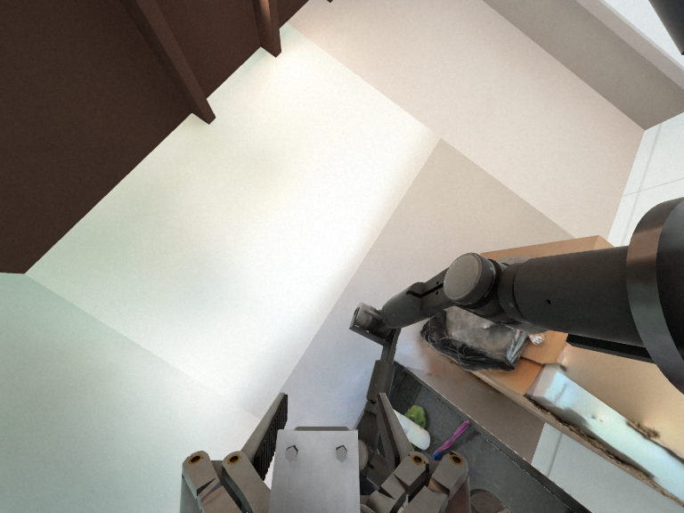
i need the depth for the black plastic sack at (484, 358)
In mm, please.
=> Around 782mm.
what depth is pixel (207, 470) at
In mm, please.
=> Around 101mm.
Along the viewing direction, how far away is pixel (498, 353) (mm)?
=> Around 786mm.
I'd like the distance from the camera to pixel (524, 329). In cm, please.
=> Around 37.2cm.
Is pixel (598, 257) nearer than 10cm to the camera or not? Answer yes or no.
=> No.
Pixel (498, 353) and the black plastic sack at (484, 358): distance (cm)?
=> Around 5.8cm.
